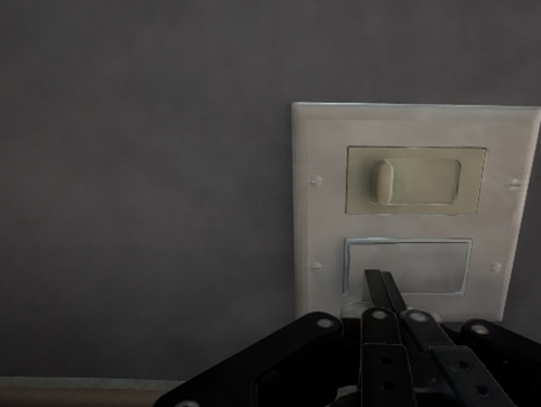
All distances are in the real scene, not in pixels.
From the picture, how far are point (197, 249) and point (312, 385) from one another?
0.11 metres

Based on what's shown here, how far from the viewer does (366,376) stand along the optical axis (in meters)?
0.08

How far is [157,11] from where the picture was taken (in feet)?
0.61

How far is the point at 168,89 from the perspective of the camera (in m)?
0.19

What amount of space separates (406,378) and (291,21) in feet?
0.51

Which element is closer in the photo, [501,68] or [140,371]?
[501,68]

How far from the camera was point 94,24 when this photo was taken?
18.9 cm

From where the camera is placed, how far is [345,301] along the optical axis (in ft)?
0.66

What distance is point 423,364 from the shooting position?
96mm

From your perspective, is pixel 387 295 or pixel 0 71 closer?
pixel 387 295

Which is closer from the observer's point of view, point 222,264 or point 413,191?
point 413,191

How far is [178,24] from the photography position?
0.18 meters

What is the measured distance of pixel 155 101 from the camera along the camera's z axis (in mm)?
194

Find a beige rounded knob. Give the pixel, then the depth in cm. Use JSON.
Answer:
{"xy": [385, 167], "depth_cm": 17.5}

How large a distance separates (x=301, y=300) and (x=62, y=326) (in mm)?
136

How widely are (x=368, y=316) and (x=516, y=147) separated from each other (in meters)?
0.12

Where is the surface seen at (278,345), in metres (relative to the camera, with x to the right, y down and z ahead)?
(0.002, 0.039, 0.103)

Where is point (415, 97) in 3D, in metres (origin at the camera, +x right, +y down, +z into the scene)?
(0.069, -0.050, 0.179)
